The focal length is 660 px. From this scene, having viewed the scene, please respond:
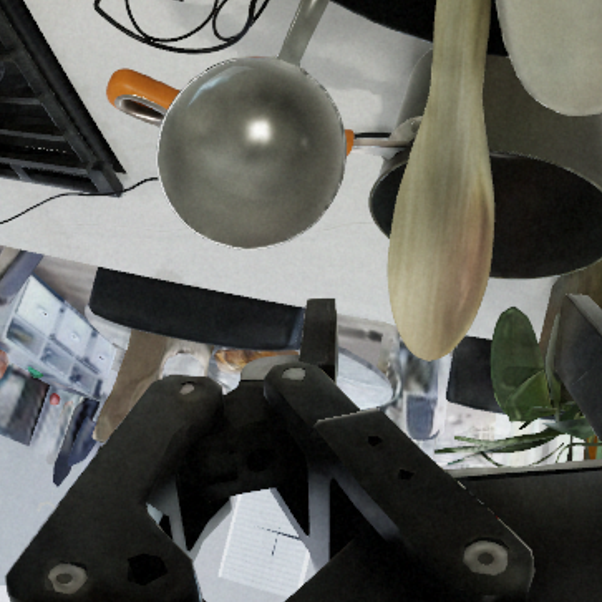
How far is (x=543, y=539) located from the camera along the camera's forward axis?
0.267ft

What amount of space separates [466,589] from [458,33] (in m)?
0.190

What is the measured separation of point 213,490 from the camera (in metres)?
0.118

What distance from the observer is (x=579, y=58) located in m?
0.201

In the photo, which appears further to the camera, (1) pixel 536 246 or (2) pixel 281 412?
(1) pixel 536 246

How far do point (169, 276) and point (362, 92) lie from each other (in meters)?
0.594

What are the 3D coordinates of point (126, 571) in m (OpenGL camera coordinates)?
(-0.021, -0.033, -0.075)

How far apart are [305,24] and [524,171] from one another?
0.360 meters

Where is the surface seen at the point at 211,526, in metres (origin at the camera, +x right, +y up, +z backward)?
(-0.017, -0.042, -0.118)

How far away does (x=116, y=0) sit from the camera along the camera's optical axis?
0.459 metres

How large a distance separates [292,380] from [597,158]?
0.316m

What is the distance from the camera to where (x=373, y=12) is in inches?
8.36

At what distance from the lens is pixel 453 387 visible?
1.149 m

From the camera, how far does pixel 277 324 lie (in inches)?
46.62

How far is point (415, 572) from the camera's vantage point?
0.246 ft

